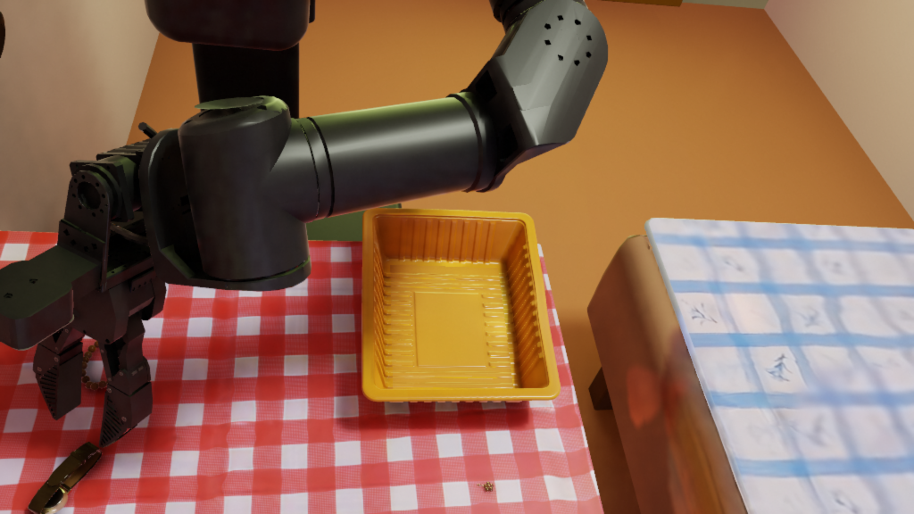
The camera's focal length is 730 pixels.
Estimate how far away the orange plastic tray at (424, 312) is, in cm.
80.1
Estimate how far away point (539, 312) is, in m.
0.806
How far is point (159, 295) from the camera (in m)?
0.589
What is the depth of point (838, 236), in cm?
143.5
